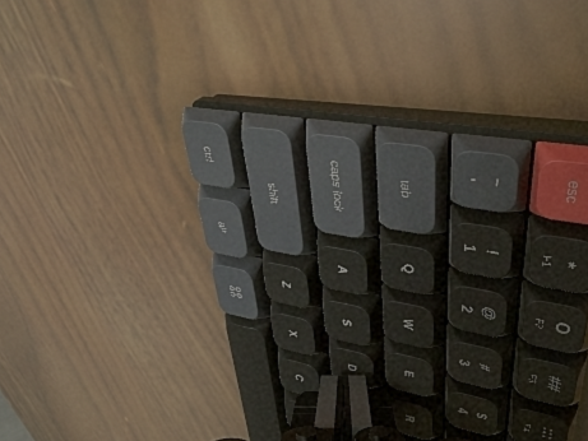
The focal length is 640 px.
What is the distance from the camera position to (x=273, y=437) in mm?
234

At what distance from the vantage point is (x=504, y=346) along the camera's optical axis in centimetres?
16.7

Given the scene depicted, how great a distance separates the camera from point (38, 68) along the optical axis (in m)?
0.218

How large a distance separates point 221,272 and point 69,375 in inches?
5.87

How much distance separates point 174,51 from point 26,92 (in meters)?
0.067

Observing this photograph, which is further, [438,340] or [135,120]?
[135,120]

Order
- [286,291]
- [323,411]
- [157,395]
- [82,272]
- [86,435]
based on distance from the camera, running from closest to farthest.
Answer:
[323,411]
[286,291]
[82,272]
[157,395]
[86,435]

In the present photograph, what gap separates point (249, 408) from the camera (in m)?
0.232

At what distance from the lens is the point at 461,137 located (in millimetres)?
146

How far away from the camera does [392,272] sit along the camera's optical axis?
0.170 metres

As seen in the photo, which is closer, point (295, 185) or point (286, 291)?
point (295, 185)

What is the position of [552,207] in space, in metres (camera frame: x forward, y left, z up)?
(0.139, -0.058, 0.003)

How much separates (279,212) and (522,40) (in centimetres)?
7.7

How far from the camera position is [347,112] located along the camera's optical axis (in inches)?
6.41

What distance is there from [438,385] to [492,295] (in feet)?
0.136

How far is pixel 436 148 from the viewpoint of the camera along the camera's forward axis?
147 mm

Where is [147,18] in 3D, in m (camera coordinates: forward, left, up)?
(0.189, 0.042, 0.058)

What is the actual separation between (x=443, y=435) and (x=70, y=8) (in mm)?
178

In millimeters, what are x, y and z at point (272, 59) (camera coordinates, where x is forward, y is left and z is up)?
(177, 6, 44)

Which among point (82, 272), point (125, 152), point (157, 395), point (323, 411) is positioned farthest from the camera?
point (157, 395)

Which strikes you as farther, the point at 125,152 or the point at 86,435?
the point at 86,435

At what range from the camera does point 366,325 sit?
0.184 m

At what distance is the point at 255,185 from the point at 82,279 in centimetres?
12.2
